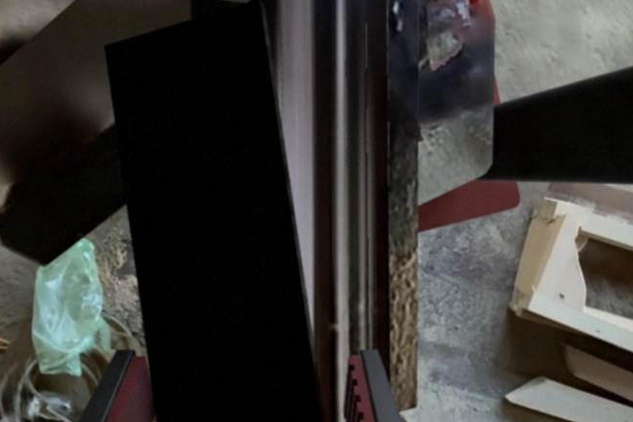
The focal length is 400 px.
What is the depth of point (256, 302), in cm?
9.6
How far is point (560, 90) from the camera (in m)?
0.619
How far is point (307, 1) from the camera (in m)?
0.115
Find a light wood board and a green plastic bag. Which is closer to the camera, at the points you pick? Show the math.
Light wood board: at (616, 413), depth ~ 129.4 cm
Green plastic bag: at (66, 290), depth ~ 108.0 cm
Comparison: 108.0 < 129.4
Closer: green plastic bag
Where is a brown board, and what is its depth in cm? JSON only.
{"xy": [623, 387], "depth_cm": 125.6}
